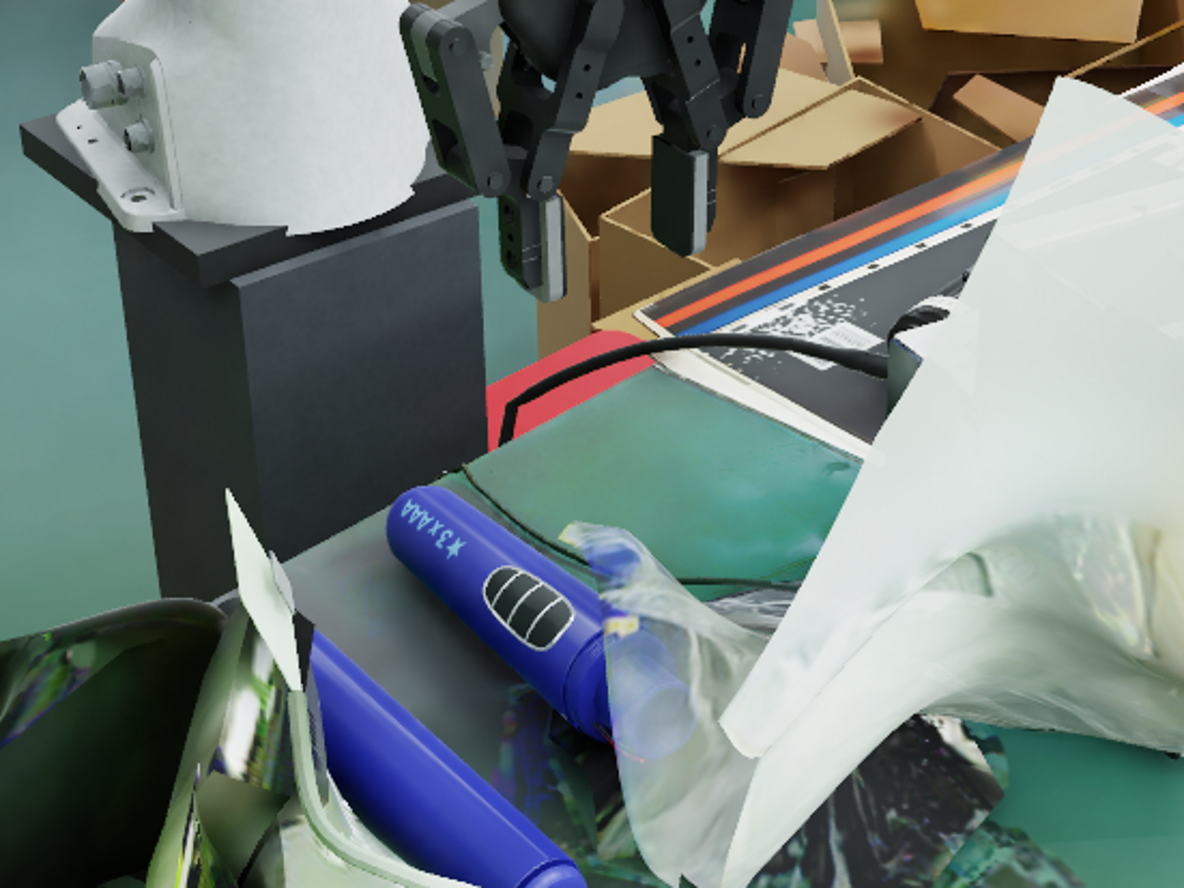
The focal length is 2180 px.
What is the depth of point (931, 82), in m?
2.576
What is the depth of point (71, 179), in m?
1.141
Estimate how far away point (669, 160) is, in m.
0.715
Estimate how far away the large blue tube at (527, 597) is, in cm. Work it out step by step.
Physical span ~ 3.6 cm
Edge pixels: (485, 642), (558, 566)
Apparent span = sqrt((558 - 485)**2 + (642 - 566)**2) = 105 px
Distance from the camera = focal length * physical span / apparent span = 2180 * 3.6 / 105 = 74.7 cm
